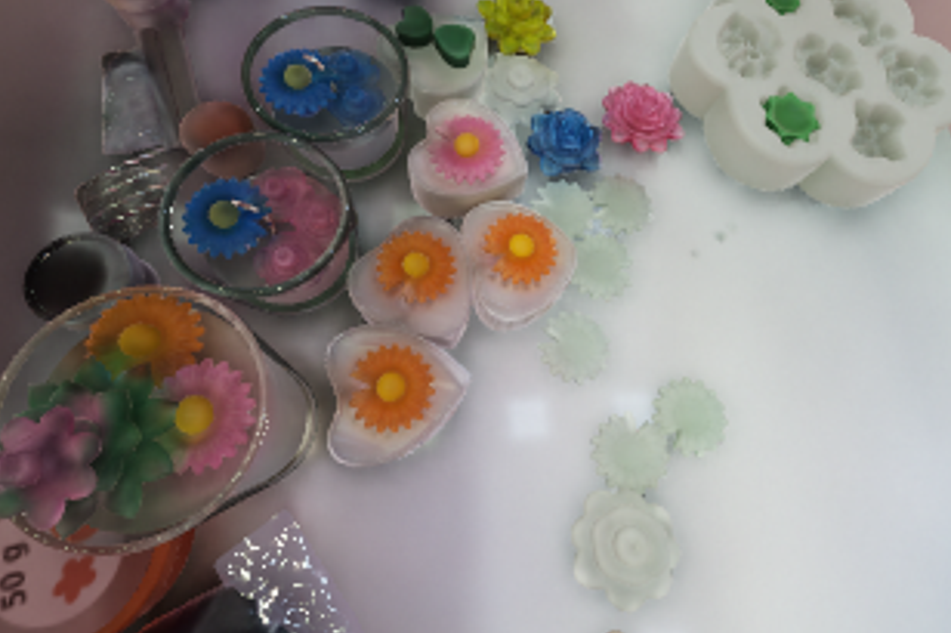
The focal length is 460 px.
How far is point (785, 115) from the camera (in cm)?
19.2
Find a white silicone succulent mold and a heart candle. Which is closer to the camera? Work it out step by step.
White silicone succulent mold: at (884, 112), depth ≈ 19.7 cm
Heart candle: at (402, 378), depth ≈ 14.8 cm
Compare the depths: 14.8 < 19.7
Closer: heart candle
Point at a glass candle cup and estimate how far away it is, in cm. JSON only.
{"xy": [134, 446], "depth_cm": 9.4}
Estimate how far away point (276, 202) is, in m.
0.156
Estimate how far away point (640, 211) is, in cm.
19.3
